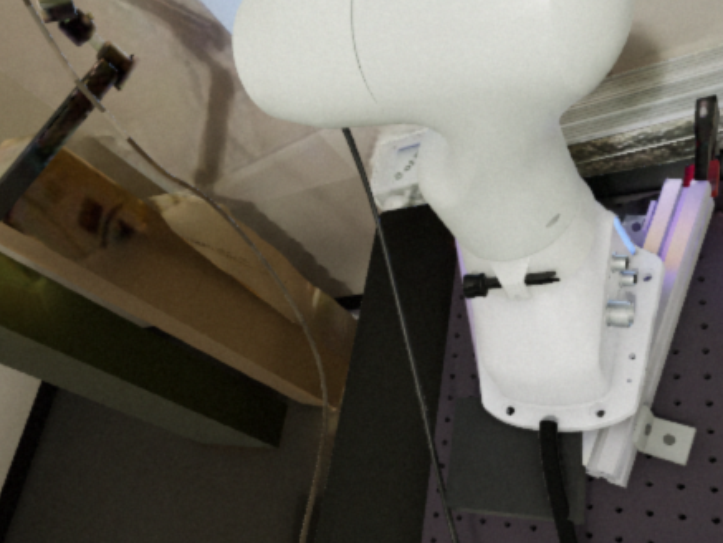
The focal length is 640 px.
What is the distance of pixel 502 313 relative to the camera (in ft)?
1.78

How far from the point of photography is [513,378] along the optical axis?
553 millimetres

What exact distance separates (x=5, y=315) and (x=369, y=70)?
105.0cm

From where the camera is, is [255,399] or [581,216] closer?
[581,216]

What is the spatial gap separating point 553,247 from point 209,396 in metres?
1.22

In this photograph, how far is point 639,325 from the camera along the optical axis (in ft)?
1.86

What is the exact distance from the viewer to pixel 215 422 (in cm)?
158.6

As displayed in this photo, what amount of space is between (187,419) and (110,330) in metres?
0.39

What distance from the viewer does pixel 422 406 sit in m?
0.61

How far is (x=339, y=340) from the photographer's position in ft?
5.12

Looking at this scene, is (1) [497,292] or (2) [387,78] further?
(1) [497,292]

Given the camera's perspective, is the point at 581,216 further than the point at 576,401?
No

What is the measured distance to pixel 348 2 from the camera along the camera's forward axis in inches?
13.88

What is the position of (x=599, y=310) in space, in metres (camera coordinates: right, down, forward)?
(0.194, 0.032, 0.525)

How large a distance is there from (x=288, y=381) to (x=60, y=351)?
1.740ft

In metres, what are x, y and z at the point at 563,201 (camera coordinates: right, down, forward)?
(0.150, -0.052, 0.479)

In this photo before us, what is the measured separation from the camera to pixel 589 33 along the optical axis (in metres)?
0.31
